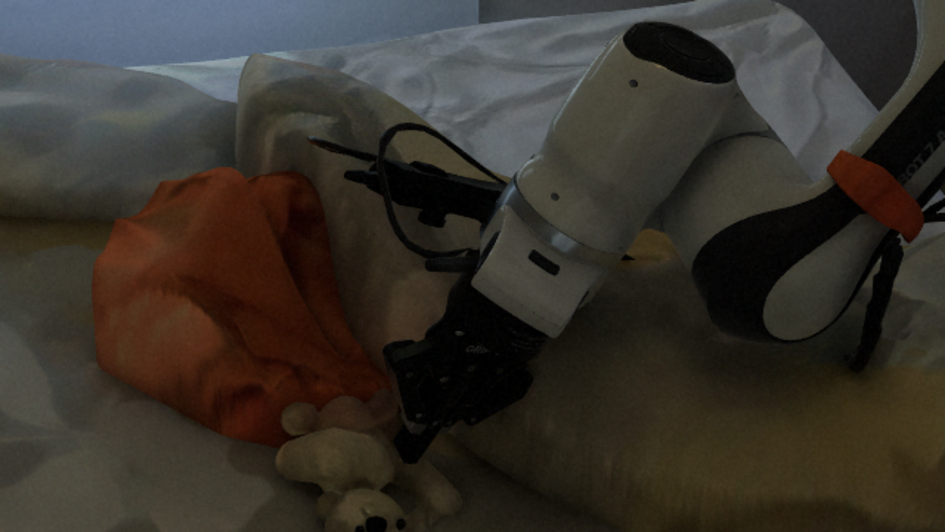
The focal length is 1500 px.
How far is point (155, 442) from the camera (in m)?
1.136
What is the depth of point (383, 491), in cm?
109.6
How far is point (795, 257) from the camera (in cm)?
87.5
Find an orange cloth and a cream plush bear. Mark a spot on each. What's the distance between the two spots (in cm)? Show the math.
Orange cloth: pixel (211, 316), depth ≈ 111.2 cm
Cream plush bear: pixel (349, 461), depth ≈ 105.5 cm
Offset across the image ≈ 14.6 cm
Depth offset = 111.2 - 105.5 = 5.7 cm
Total distance = sqrt(offset across the image^2 + depth offset^2) = sqrt(14.6^2 + 5.7^2) = 15.7 cm
